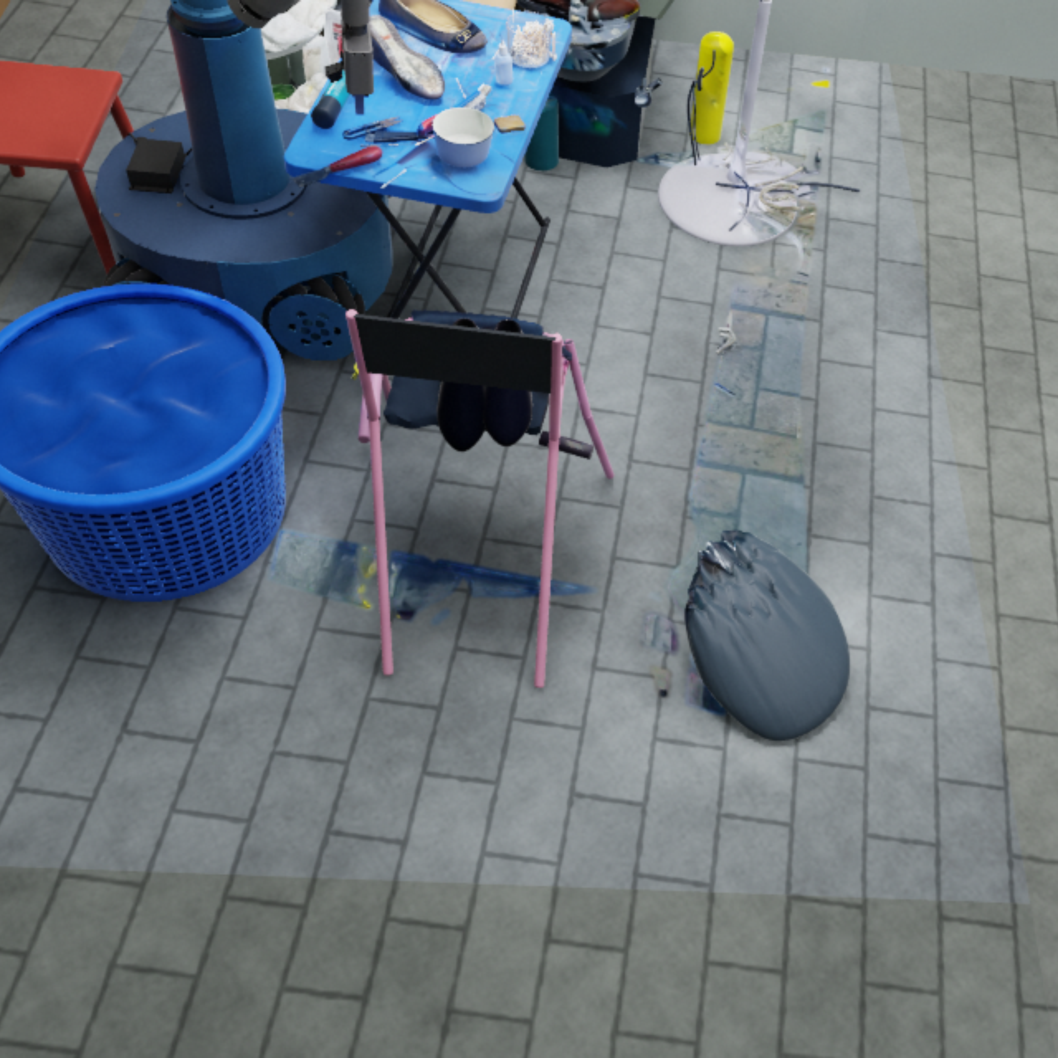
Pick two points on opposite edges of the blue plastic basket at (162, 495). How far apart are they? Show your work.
True span ≈ 57.6 cm
Opposite edges: (120, 284), (120, 600)
Span in the image = 600 − 284 = 316 px
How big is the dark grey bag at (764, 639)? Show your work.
True span ≈ 36.1 cm
Opposite edges: (695, 570), (834, 709)
Span in the image = √((834 − 695)² + (709 − 570)²) = 197 px
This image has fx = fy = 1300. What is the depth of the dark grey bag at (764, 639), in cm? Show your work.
Depth = focal length × true span ÷ span in the image = 1300 × 36.1 ÷ 197 = 238.2 cm
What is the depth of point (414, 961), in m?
2.030
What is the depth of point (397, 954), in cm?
203.3
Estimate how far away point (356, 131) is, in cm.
245.9
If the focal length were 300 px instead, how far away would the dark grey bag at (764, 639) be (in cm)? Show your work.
Depth = focal length × true span ÷ span in the image = 300 × 36.1 ÷ 197 = 55.0 cm
